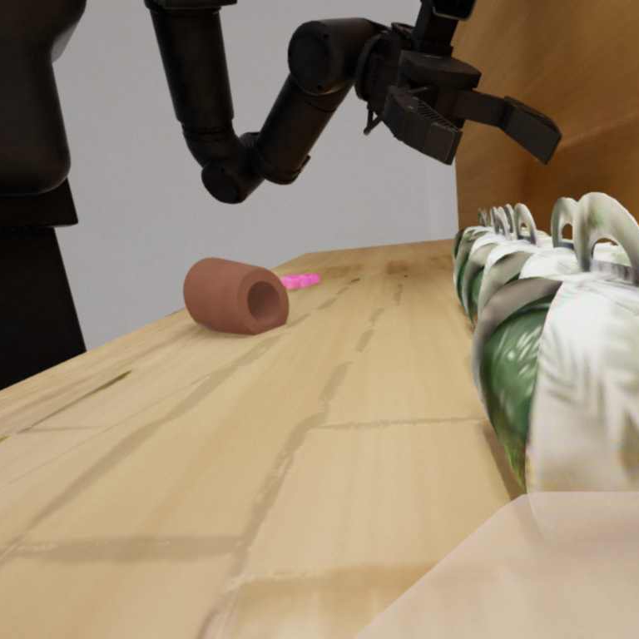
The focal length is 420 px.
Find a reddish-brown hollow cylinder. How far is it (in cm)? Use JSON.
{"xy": [235, 305], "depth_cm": 32.8}
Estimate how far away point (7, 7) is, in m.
0.370
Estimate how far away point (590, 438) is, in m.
0.090
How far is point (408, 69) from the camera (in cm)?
40.2
